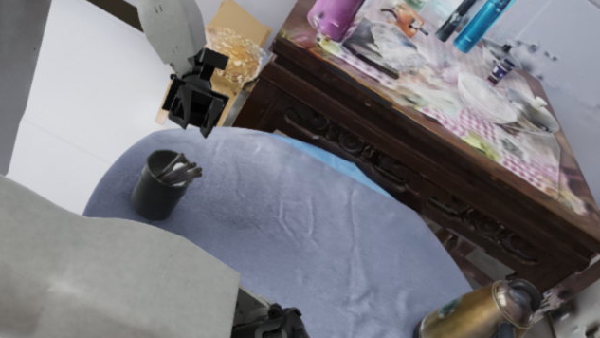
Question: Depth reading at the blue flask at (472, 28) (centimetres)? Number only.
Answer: 176.4

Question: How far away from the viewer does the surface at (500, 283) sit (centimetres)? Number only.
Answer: 90.3

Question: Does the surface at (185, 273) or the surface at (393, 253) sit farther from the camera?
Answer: surface at (393, 253)

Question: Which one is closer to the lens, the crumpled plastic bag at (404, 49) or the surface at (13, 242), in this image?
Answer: surface at (13, 242)

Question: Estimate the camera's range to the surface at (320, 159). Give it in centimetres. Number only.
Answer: 123.6

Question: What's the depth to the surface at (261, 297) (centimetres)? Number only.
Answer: 41.3

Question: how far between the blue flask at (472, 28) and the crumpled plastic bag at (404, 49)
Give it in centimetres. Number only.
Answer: 51.9

